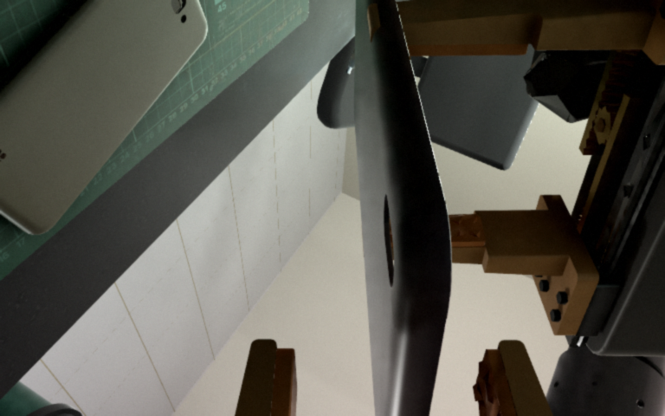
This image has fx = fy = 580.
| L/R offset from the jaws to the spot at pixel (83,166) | 5.1 inches to the left |
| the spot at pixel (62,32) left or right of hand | left |
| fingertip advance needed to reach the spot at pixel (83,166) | 6.6 inches |
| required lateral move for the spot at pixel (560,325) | right |
